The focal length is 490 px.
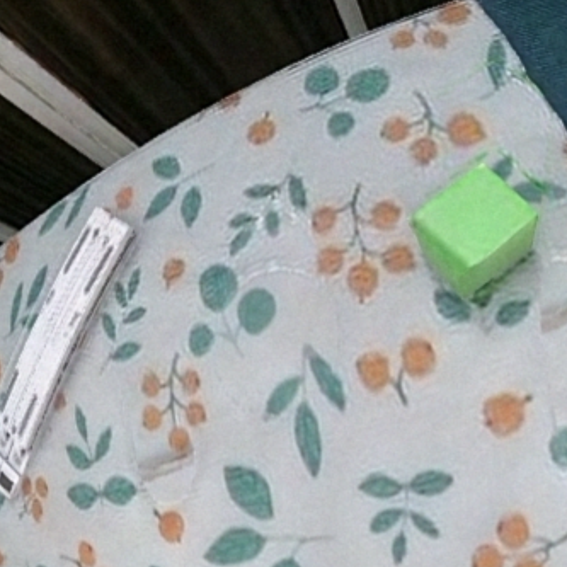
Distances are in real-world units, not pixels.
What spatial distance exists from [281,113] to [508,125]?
0.577ft

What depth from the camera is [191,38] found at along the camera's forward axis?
0.692 metres

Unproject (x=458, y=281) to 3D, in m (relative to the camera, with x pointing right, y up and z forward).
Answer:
(0.093, 0.002, 0.250)

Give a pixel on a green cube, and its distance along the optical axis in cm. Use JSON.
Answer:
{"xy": [467, 244], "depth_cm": 24.4}

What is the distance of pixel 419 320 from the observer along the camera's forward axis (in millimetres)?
290

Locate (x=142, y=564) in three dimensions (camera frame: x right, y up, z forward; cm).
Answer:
(-11.4, -20.4, 31.7)

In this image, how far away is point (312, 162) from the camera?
35.6 centimetres

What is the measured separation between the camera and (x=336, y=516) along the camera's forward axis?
0.900 ft

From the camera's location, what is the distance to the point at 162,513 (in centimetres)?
32.2

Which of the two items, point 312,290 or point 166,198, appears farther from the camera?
point 166,198

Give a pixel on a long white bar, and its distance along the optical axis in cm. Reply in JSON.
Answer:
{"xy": [57, 348], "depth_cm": 39.0}

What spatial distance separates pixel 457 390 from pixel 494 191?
117 millimetres

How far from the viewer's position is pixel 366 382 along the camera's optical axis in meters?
0.292

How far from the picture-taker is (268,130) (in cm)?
38.2

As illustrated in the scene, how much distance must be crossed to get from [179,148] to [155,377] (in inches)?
7.63

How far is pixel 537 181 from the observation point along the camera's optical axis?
0.933 ft

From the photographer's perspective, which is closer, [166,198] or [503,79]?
[503,79]

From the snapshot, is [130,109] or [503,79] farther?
[130,109]

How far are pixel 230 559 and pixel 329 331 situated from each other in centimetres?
16.8
